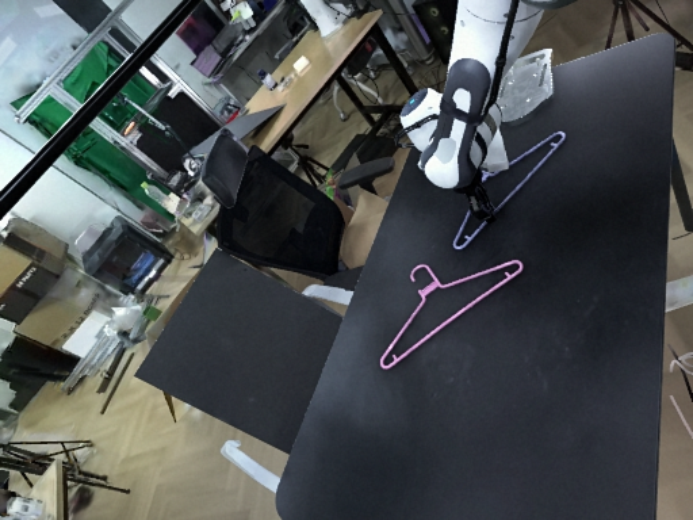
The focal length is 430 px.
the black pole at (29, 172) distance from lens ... 55.5 centimeters
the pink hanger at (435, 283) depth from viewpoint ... 102.5 centimeters
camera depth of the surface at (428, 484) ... 77.5 centimeters
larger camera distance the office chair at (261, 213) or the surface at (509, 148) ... the office chair at (261, 213)
